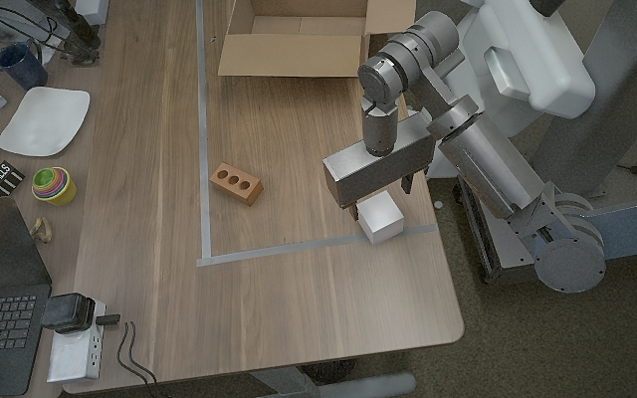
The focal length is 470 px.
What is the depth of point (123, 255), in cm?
96.9
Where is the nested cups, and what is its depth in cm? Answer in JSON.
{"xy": [53, 192], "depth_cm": 105.7}
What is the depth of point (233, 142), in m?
1.072
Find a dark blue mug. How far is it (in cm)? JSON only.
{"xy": [13, 62], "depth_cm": 126.8}
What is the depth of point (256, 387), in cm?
165.0
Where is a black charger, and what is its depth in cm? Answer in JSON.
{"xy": [57, 310], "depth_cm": 82.2}
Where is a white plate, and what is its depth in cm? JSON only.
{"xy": [35, 121], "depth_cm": 123.5}
